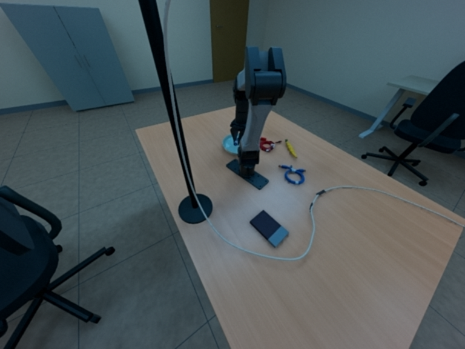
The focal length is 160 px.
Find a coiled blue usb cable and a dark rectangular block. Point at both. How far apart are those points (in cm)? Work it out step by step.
Coiled blue usb cable: at (296, 183), depth ≈ 65.5 cm
Dark rectangular block: at (264, 221), depth ≈ 52.7 cm
Difference in the image plane ≈ 20.1 cm
Depth difference = 65.5 - 52.7 = 12.8 cm
Distance = sqrt(difference in the image plane^2 + depth difference^2) = sqrt(20.1^2 + 12.8^2) = 23.8 cm
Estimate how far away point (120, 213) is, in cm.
134.1
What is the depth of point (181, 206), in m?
0.555
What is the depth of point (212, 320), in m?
0.901
